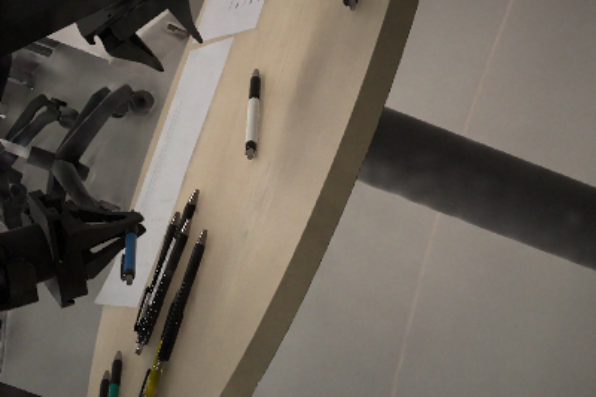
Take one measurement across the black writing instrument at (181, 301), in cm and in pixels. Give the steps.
True size ≈ 12.9 cm
Opposite edges: (158, 373), (201, 244)
Size in the image = sqrt((201 - 158)^2 + (373 - 244)^2) = 136 px
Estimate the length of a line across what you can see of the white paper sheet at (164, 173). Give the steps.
True size ≈ 30.3 cm
Opposite edges: (115, 305), (215, 41)
Size in the image = sqrt((215 - 115)^2 + (305 - 41)^2) = 282 px
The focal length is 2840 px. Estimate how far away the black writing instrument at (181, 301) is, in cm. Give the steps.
Depth = focal length * true size / size in the image = 2840 * 12.9 / 136 = 269.4 cm
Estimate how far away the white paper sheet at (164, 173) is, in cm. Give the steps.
Depth = focal length * true size / size in the image = 2840 * 30.3 / 282 = 305.1 cm
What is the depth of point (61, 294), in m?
2.735
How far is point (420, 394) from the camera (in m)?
4.479
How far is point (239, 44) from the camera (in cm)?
293.3
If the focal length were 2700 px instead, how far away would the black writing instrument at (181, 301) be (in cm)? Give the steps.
Depth = focal length * true size / size in the image = 2700 * 12.9 / 136 = 256.1 cm
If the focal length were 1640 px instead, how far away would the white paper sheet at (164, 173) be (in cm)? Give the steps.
Depth = focal length * true size / size in the image = 1640 * 30.3 / 282 = 176.2 cm
